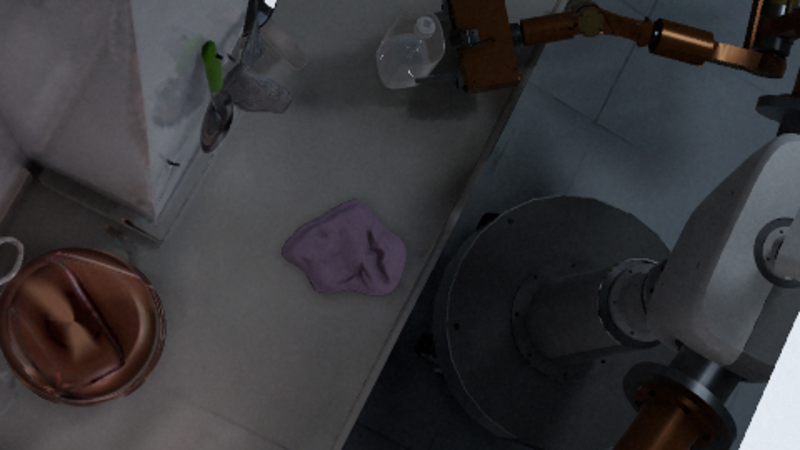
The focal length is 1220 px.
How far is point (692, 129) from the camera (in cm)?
302.0
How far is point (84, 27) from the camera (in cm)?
94.7
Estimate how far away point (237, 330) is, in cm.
192.7
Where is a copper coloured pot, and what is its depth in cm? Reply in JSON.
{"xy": [84, 310], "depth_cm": 168.0}
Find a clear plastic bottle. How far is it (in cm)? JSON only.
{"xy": [399, 64], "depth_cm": 185.9}
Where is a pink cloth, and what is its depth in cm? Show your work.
Pixel: (337, 240)
Opposite edges: (312, 220), (386, 293)
Apparent size = √((386 − 312)² + (293 − 220)²) = 104 px
Real size ≈ 16.7 cm
Depth = focal length × real size / apparent size = 1220 × 16.7 / 104 = 195.9 cm
